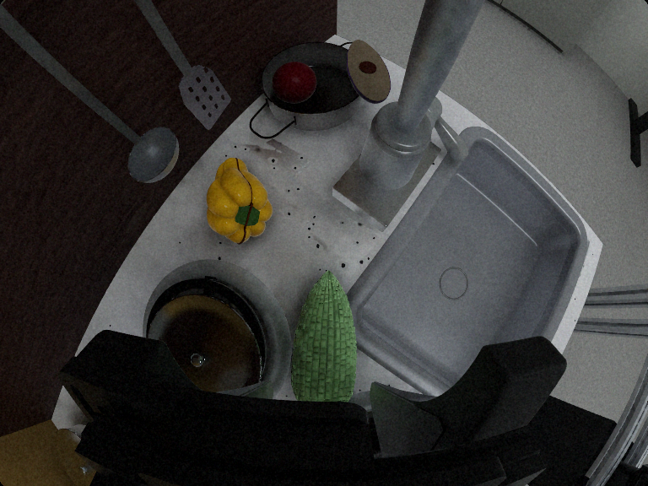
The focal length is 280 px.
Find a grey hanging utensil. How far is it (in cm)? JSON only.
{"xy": [164, 155], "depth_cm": 16.1}
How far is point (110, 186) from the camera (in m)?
0.151
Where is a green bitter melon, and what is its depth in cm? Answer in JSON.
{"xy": [330, 315], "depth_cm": 16.0}
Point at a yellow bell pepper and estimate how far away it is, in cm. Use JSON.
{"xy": [242, 196], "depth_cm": 16.5}
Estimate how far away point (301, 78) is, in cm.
19.1
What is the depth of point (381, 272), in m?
0.197
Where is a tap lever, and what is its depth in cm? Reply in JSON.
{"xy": [458, 148], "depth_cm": 18.9}
